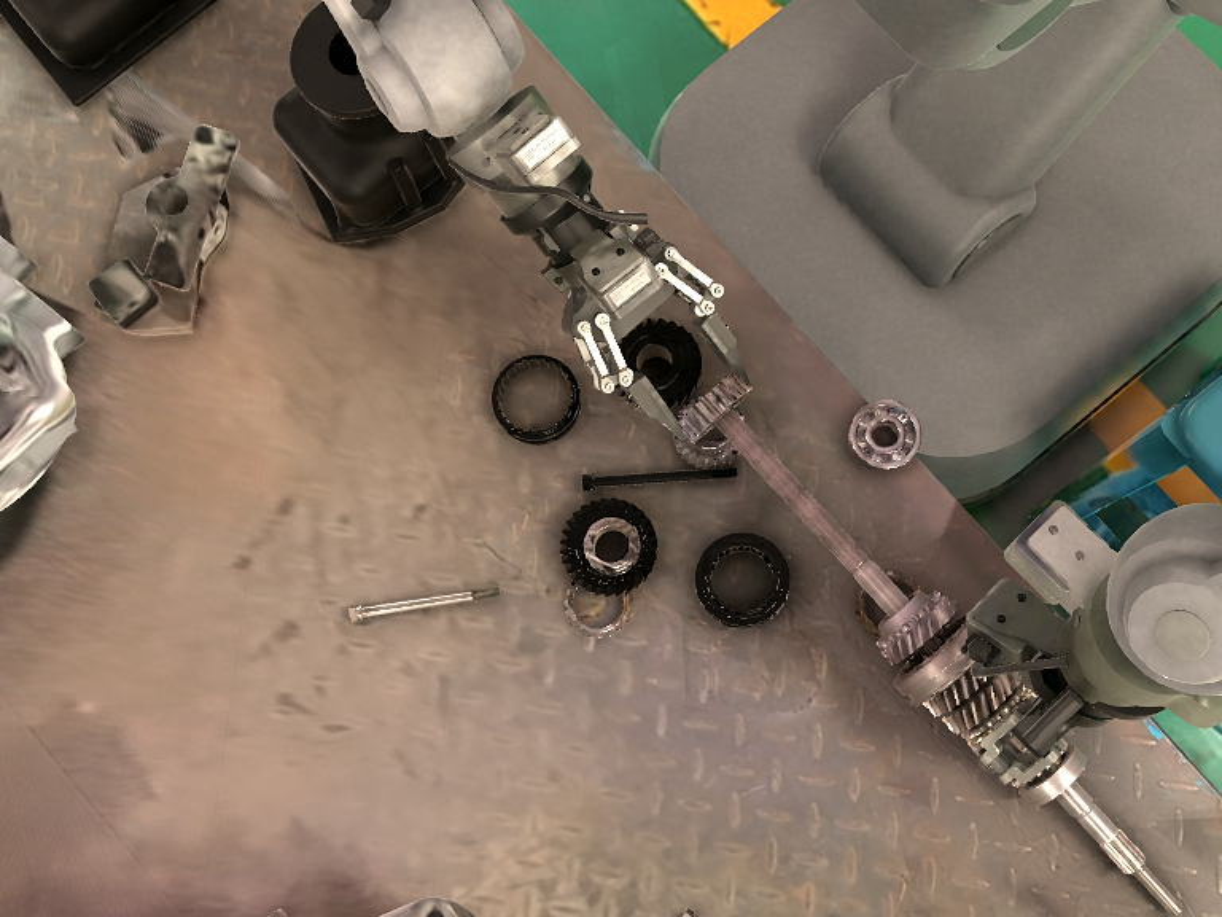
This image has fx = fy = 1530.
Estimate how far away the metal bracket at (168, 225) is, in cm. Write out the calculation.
True size: about 17.1 cm
Endpoints: (130, 334), (204, 124)
Size in the image = sqrt((204 - 130)^2 + (334 - 124)^2) = 223 px
Depth = focal length * true size / size in the image = 1530 * 17.1 / 223 = 117.3 cm
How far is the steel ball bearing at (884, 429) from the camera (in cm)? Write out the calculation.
True size: about 5.4 cm
Endpoints: (884, 399), (884, 472)
Size in the image = 472 - 399 = 73 px
Depth = focal length * true size / size in the image = 1530 * 5.4 / 73 = 113.2 cm
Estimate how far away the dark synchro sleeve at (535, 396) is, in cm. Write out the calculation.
True size: about 6.6 cm
Endpoints: (517, 359), (556, 439)
Size in the image = sqrt((556 - 517)^2 + (439 - 359)^2) = 89 px
Depth = focal length * true size / size in the image = 1530 * 6.6 / 89 = 113.5 cm
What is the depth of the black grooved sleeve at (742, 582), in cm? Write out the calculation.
True size: about 7.0 cm
Endpoints: (742, 531), (742, 628)
Size in the image = 628 - 531 = 97 px
Depth = focal length * true size / size in the image = 1530 * 7.0 / 97 = 110.4 cm
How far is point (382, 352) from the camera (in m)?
1.18
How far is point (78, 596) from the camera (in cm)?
115.4
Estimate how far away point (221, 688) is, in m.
1.13
